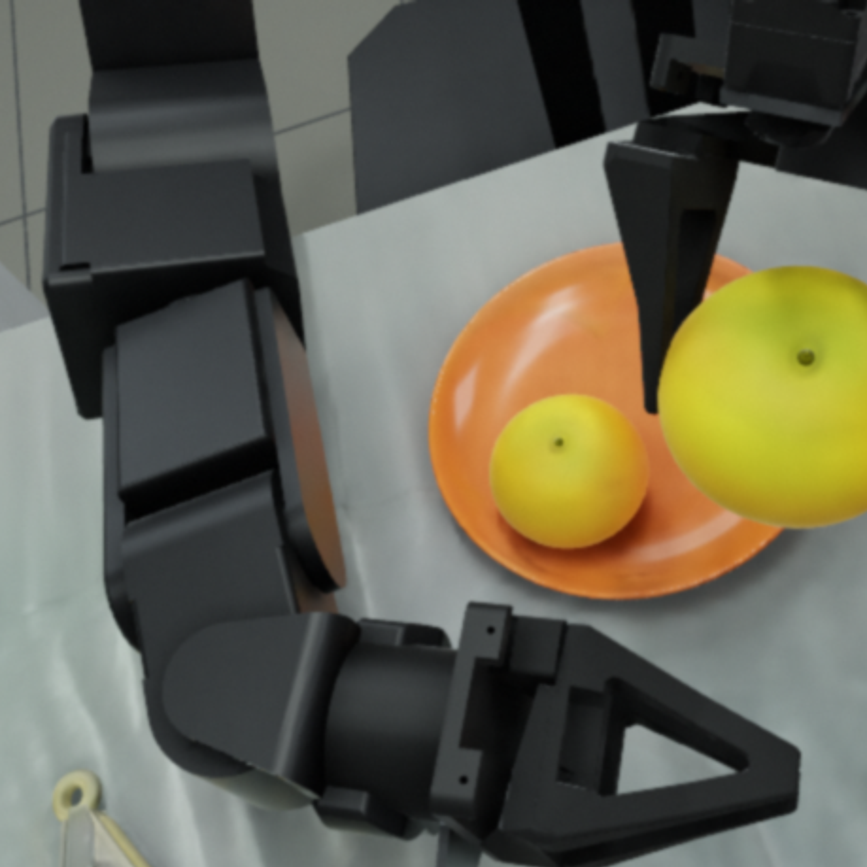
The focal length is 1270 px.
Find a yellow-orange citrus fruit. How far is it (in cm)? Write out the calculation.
Pixel: (803, 433)
Opposite edges: (752, 521), (826, 268)
Apparent size = sqrt((826 - 752)**2 + (521 - 268)**2) = 264 px
Physical size ~ 7.2 cm
Depth = focal length * physical size / apparent size = 1270 * 7.2 / 264 = 34.6 cm
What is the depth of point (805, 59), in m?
0.243
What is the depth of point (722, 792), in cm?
38.1
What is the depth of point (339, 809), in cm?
40.6
